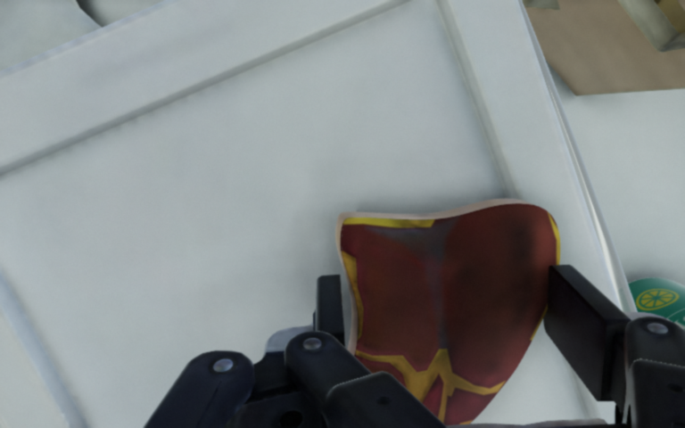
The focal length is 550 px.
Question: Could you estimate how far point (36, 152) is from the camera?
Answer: The camera is 6.4 in from point (36, 152).

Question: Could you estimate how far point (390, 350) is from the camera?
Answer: The camera is 6.5 in from point (390, 350).

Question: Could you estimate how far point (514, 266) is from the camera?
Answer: The camera is 6.4 in from point (514, 266).

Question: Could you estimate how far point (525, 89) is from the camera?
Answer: The camera is 6.6 in from point (525, 89).

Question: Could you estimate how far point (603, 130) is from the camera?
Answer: The camera is 11.8 in from point (603, 130).

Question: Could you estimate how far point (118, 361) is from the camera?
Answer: The camera is 7.0 in from point (118, 361).

